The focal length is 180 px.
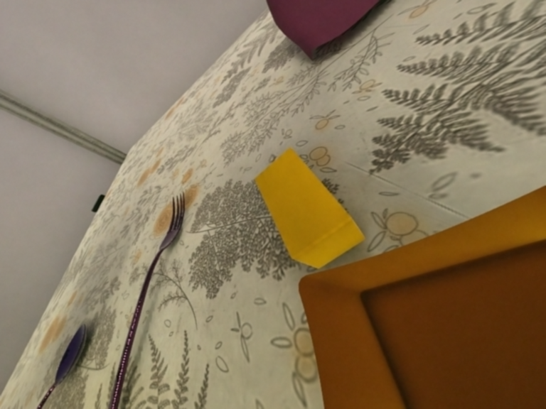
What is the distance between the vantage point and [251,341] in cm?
8.5

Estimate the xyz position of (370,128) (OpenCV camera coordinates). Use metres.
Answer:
(0.053, -0.041, 0.096)

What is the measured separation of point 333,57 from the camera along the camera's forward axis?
0.466 ft

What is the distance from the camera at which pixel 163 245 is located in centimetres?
16.3

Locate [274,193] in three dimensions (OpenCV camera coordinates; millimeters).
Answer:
(0, -5, 82)

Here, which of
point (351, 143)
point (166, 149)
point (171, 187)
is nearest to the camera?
point (351, 143)

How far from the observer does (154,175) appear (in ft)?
0.95

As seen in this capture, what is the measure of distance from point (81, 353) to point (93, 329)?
0.070ft

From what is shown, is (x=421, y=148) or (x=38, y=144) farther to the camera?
(x=38, y=144)

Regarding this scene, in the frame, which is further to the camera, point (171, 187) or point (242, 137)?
point (171, 187)

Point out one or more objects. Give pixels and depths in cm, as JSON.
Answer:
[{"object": "yellow block", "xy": [300, 228], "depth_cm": 6.6}, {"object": "dark purple fork", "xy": [170, 234], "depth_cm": 17.1}, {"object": "dark purple spoon", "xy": [66, 359], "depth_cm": 18.2}]

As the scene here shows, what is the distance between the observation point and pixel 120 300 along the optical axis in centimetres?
17.9

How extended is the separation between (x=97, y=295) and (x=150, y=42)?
0.45m

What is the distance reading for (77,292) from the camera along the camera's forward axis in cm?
26.8

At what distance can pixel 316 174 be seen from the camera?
10.4cm

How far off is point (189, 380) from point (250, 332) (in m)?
0.05

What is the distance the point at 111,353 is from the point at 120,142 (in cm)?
59.9

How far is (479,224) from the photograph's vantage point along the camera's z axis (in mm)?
13
